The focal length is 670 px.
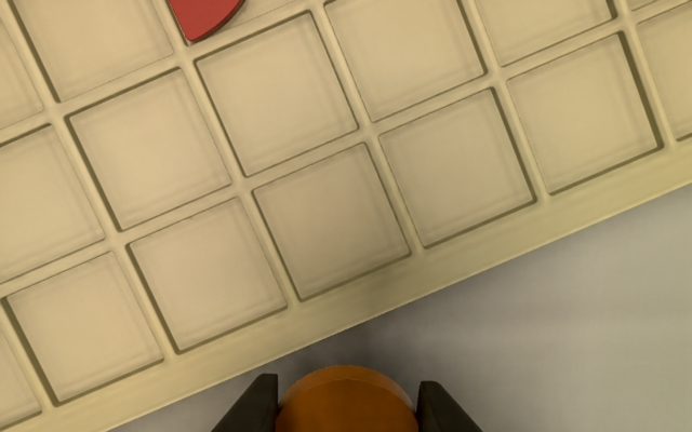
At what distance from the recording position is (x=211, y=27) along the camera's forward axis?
135mm

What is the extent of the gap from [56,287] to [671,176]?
0.136 metres

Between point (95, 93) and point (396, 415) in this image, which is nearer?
point (396, 415)

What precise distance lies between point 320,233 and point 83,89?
0.192ft

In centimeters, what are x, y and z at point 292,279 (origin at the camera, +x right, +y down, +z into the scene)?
(-1.2, 1.4, 14.7)

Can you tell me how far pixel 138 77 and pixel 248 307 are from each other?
0.178ft

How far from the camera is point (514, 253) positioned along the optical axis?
0.145 m

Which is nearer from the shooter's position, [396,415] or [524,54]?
[396,415]

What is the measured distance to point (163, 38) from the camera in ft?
0.458

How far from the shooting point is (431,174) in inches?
5.71

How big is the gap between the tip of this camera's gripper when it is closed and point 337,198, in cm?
4.8

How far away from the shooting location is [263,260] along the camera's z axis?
14.6 cm

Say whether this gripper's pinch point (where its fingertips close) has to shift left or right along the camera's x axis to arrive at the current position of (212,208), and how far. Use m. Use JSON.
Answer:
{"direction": "left", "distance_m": 0.029}

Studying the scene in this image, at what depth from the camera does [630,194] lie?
0.144 m

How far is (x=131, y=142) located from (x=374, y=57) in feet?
0.180

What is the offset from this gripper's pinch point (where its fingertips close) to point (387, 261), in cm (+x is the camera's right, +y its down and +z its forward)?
(0.9, -2.2, 3.3)

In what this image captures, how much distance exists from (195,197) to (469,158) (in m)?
0.060

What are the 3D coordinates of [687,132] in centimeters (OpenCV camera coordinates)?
(7.4, -1.8, 14.5)

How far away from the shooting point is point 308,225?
0.146 m

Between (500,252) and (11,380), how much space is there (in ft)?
0.366

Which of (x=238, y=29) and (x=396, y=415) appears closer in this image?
(x=396, y=415)

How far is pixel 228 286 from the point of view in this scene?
0.147 metres

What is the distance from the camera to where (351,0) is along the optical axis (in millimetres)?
140

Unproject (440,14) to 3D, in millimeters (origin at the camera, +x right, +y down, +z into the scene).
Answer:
(20, -43, 141)
